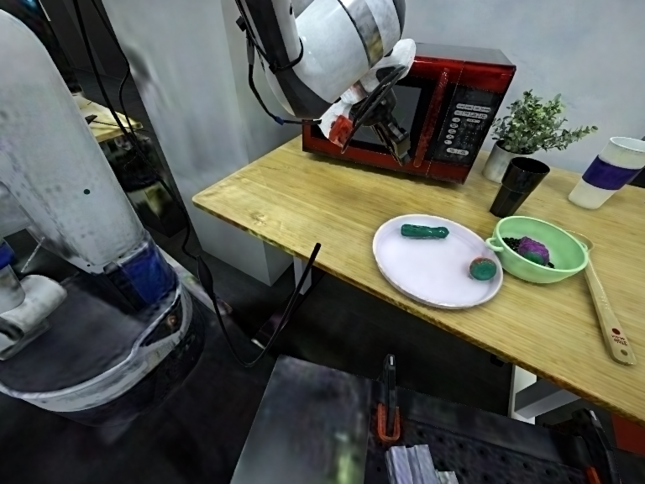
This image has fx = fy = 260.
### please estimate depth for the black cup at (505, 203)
The distance between the lens and the black cup at (505, 203) is 615 mm.

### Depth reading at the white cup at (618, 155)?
The scene depth at the white cup at (618, 155) is 588 mm.

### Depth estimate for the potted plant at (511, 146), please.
The distance from the camera to the potted plant at (511, 146) comes out to 664 mm.

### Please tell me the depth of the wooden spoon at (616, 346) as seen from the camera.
The estimated depth of the wooden spoon at (616, 346) from the camera is 402 mm.

